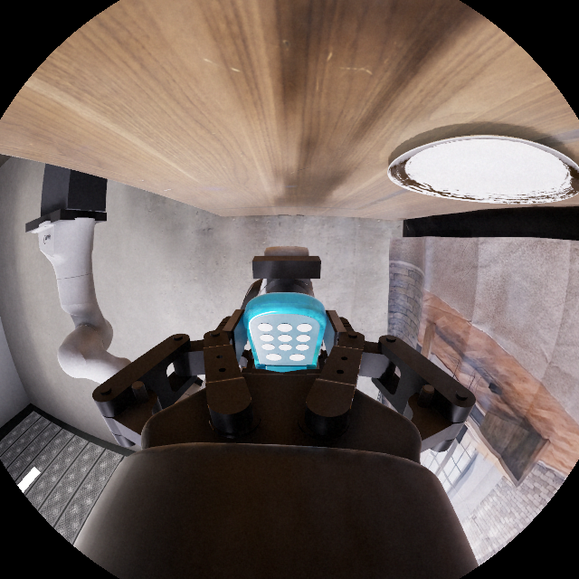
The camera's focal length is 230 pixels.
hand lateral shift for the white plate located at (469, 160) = Right by 198 mm
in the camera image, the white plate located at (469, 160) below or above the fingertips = Above
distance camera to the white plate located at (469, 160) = 168 mm
